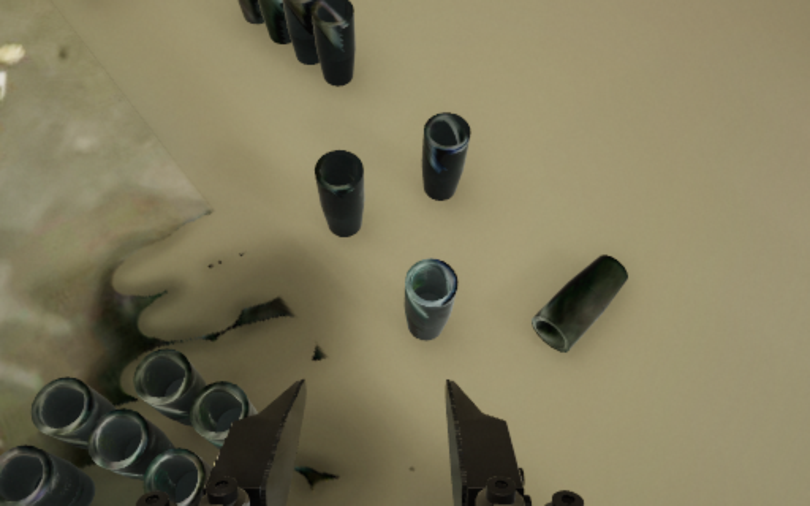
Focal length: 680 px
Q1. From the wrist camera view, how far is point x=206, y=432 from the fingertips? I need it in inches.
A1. ~4.0 inches

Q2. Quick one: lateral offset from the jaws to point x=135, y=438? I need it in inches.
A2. left by 4.4 inches

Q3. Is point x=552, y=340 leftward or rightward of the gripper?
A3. right

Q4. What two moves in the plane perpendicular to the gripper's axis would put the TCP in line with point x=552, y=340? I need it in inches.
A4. right by 3.3 inches, down by 1.9 inches

